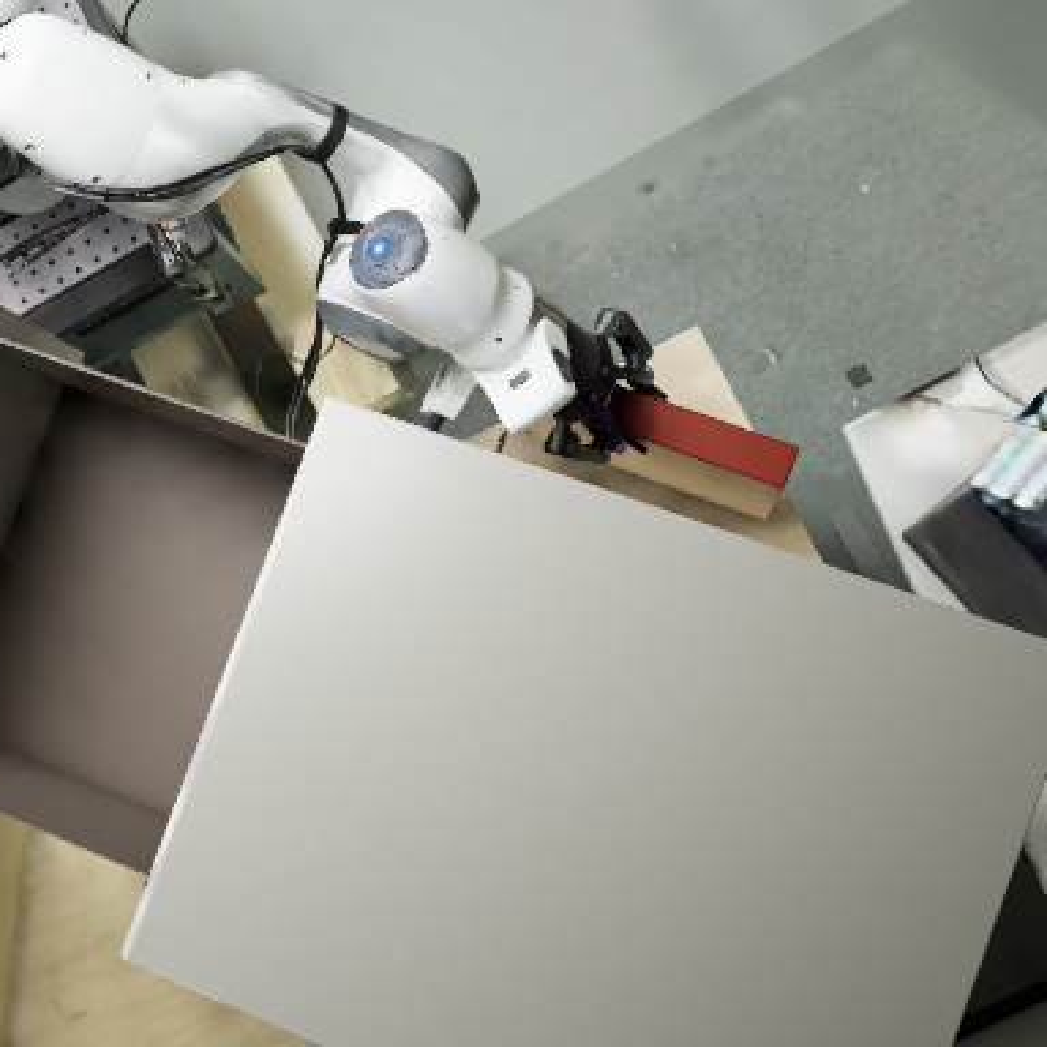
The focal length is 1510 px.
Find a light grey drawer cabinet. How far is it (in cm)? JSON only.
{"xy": [418, 642], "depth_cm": 93.3}
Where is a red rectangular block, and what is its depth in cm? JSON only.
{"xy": [715, 464], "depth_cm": 133.7}
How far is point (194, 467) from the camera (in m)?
1.303
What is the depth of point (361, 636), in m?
0.941
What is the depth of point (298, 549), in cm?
95.5
